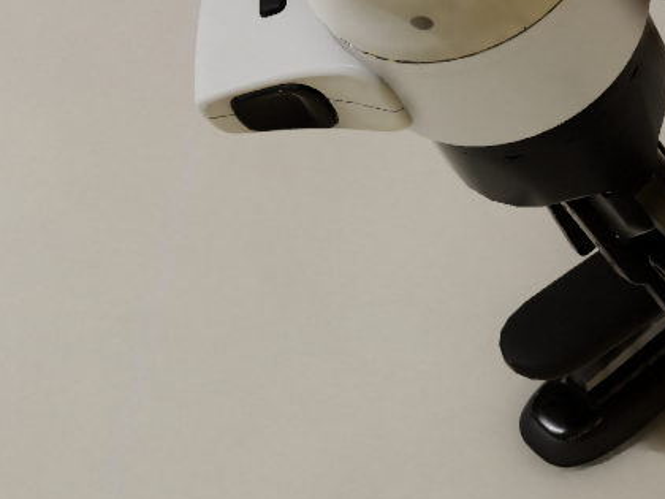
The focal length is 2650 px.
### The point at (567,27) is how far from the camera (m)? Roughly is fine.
0.70

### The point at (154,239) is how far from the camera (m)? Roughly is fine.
1.01

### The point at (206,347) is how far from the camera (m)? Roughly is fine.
0.97

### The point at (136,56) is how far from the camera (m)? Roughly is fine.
1.07

